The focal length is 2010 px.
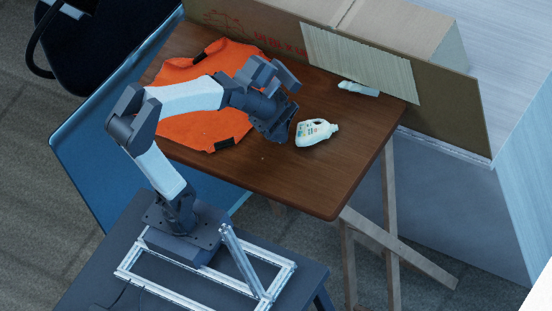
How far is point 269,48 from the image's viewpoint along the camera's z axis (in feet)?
15.31

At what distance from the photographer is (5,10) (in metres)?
6.02

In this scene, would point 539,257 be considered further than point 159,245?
Yes

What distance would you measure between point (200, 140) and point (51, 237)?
1061 millimetres

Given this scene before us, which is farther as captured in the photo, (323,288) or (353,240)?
(353,240)

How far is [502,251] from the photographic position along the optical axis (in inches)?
191.37

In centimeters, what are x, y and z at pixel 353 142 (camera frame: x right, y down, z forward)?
(17.1, -2.8, 445.4)

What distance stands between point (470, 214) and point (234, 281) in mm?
701

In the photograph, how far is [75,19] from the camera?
516.6 cm

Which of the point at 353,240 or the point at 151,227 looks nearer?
the point at 151,227

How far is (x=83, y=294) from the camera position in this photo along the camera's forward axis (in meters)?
4.50

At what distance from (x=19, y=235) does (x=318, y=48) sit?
1.36 m

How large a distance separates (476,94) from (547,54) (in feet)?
1.18

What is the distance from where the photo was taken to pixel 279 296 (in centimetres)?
436.0

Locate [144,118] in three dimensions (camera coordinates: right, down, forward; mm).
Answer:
(-269, -76, 4103)

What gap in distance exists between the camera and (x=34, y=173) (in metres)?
5.64

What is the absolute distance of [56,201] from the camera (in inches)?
219.04

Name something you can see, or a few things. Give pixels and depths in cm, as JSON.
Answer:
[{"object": "white detergent bottle", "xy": [307, 128], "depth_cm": 447.0}, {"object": "crumpled whitish strip", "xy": [371, 92], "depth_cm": 451.6}, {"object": "flat cardboard sheet", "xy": [461, 119], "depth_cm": 441.0}]
